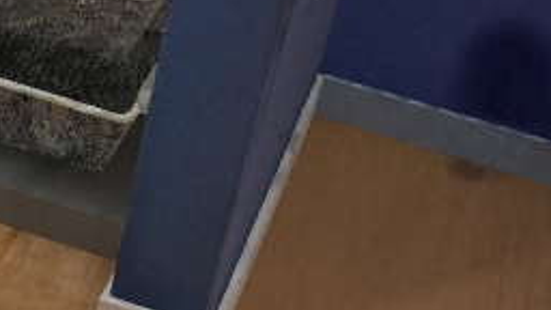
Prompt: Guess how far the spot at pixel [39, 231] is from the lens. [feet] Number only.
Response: 6.6

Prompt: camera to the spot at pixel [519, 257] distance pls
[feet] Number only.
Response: 7.4

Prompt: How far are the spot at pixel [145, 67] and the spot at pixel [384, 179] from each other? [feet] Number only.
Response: 1.5

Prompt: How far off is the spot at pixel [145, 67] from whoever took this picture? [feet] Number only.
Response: 7.5

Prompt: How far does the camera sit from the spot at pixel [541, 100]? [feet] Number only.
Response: 7.9

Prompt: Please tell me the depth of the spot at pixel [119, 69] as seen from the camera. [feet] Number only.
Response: 7.5

